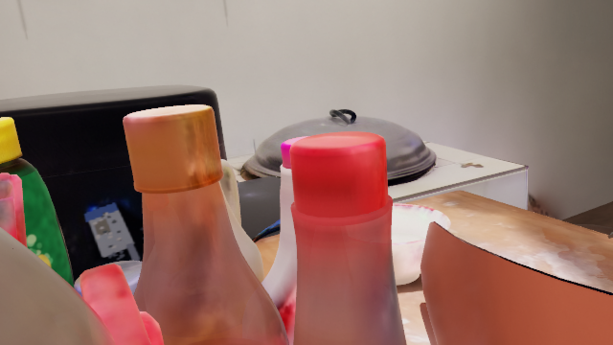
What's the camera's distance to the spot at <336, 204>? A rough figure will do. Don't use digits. thirteen centimetres
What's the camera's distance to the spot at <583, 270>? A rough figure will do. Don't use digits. fifty-one centimetres
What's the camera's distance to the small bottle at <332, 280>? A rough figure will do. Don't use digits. fourteen centimetres
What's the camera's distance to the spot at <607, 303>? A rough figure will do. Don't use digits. eight centimetres
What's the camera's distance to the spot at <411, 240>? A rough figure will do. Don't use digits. fifty-five centimetres
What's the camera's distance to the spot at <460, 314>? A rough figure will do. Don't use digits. thirteen centimetres
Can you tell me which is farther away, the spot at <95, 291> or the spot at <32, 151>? the spot at <32, 151>
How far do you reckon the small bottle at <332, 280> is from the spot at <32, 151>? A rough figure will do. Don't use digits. forty-five centimetres
